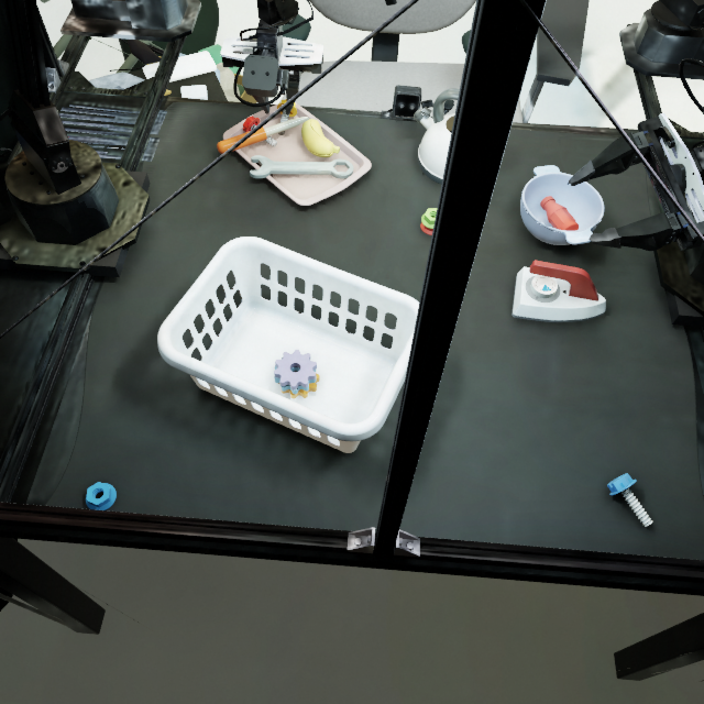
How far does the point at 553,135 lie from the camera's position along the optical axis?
1.132 meters

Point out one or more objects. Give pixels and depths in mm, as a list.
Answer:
- white basket (243, 375): 857 mm
- blue toy nut (98, 486): 764 mm
- grey wrench (306, 168): 1051 mm
- purple toy gear (307, 370): 830 mm

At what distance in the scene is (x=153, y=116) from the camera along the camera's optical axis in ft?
3.693

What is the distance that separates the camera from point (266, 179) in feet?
3.470

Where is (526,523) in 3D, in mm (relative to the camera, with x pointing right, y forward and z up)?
(200, 771, -196)

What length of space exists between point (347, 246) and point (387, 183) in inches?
5.86

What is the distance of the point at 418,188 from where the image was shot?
3.469ft

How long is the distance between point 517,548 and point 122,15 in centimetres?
112.9

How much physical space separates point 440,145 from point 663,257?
364 mm

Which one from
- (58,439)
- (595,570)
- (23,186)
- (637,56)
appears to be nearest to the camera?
(595,570)

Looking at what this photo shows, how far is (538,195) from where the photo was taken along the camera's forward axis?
1024mm

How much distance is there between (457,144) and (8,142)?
1082 mm

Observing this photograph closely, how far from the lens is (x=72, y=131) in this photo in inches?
43.52

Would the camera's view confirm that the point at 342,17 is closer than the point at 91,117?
No

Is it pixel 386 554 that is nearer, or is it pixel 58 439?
pixel 386 554

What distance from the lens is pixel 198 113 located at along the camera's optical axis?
1.138m

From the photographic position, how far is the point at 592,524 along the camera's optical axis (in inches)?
30.42

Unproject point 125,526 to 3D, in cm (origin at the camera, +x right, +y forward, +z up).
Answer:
(-24.7, 73.6, -19.1)
